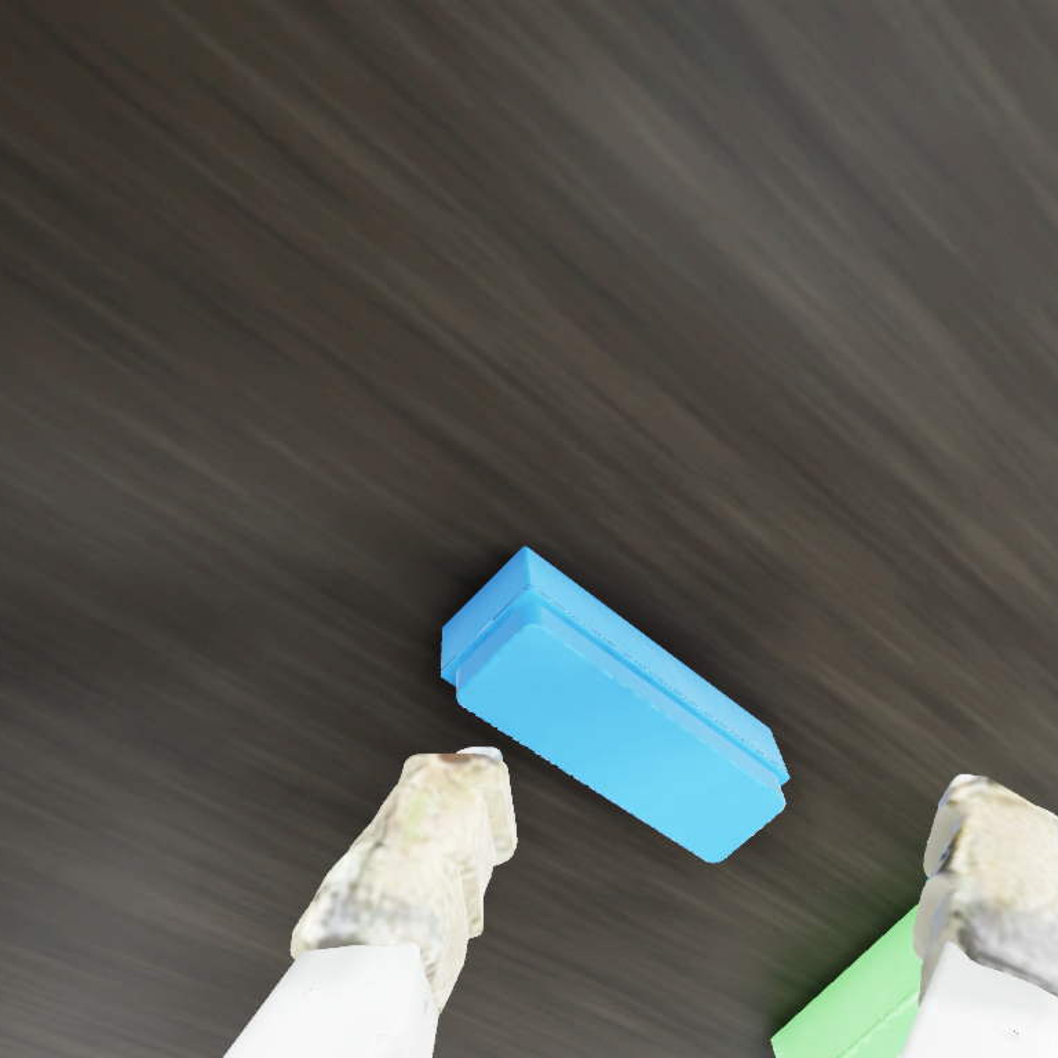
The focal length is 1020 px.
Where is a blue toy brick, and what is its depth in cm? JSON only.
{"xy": [525, 627], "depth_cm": 13.5}
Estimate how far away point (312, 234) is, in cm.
12.4
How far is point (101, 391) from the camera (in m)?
0.129
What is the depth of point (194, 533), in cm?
14.0
